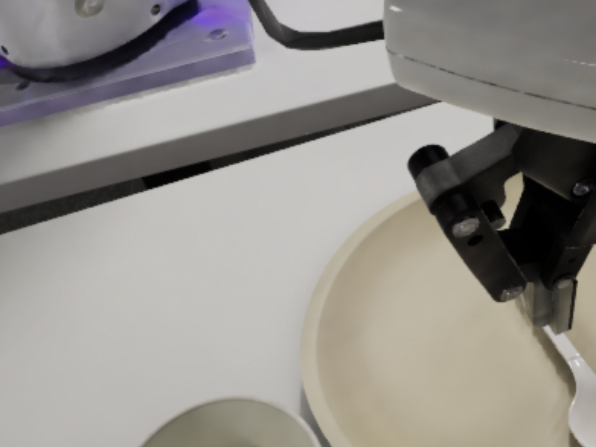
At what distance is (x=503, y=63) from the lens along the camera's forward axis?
113 mm

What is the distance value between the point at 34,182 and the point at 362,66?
0.786 ft

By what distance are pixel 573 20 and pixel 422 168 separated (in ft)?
0.386

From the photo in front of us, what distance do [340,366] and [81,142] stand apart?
0.944ft

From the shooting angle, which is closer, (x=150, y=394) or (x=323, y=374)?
(x=323, y=374)

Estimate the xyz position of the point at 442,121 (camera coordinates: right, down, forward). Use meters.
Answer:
(0.095, -0.067, 0.540)

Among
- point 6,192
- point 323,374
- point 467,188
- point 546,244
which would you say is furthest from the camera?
point 6,192

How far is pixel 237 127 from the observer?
1.860ft

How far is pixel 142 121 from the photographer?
59.4cm

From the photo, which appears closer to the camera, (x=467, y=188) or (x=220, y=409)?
(x=467, y=188)

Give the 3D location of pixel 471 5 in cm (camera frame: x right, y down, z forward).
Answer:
(2.4, -3.0, 11.4)

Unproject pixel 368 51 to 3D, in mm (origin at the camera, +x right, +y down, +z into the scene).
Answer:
(50, -123, 591)

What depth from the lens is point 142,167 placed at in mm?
581

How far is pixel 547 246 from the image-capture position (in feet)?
0.858

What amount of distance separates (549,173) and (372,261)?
0.236 m

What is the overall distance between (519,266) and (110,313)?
0.962ft

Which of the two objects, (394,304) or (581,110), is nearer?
(581,110)

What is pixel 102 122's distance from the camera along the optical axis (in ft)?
1.983

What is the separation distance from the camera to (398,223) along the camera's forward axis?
1.508ft

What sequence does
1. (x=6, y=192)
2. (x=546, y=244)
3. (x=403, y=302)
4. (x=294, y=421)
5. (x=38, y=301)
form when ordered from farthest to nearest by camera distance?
(x=6, y=192) > (x=38, y=301) > (x=403, y=302) > (x=294, y=421) > (x=546, y=244)

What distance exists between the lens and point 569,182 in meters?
0.222

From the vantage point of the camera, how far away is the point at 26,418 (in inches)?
17.52

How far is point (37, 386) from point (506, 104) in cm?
39.5
